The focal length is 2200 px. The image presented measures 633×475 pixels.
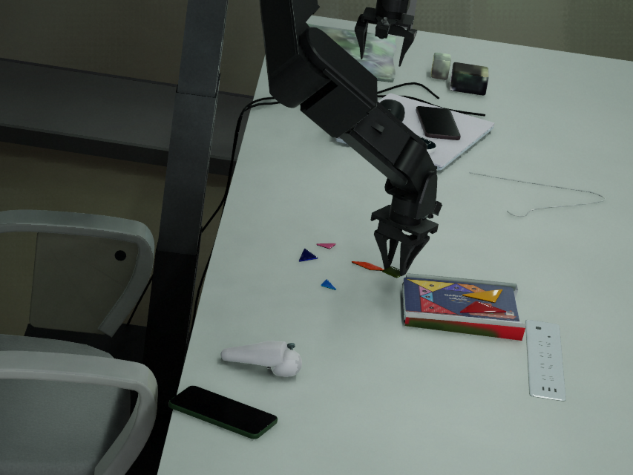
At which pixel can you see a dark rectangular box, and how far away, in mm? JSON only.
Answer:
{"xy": [459, 82], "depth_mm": 4827}

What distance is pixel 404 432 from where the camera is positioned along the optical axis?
3.382 m

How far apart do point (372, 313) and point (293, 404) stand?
1.265 feet

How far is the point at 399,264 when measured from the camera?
3.953 meters

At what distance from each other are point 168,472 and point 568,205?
140.3cm

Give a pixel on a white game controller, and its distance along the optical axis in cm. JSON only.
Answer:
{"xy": [279, 352], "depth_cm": 346.0}

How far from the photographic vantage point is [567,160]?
454.6 centimetres

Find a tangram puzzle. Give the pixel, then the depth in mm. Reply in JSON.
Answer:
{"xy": [435, 310], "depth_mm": 3746}

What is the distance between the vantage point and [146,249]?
411.8 cm

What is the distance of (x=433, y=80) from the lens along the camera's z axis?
488.8 centimetres

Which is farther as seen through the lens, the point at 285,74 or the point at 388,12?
the point at 388,12

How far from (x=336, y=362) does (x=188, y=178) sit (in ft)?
2.375

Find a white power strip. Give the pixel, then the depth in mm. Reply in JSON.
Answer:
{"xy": [557, 373], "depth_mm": 3634}

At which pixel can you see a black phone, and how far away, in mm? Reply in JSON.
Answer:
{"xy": [440, 120], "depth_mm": 4576}

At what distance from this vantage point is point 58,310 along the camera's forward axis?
4174 millimetres

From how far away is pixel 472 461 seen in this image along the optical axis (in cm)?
332.8

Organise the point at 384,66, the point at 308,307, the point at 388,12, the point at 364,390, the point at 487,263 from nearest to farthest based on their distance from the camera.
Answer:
1. the point at 364,390
2. the point at 308,307
3. the point at 487,263
4. the point at 388,12
5. the point at 384,66

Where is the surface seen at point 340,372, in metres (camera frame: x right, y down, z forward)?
(0.039, 0.217, 3.537)

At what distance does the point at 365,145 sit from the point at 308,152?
772mm

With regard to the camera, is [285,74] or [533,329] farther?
[533,329]

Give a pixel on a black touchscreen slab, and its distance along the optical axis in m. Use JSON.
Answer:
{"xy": [185, 404], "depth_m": 3.349}

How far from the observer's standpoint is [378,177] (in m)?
4.318

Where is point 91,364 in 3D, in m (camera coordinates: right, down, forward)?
(-0.369, 0.207, 3.603)
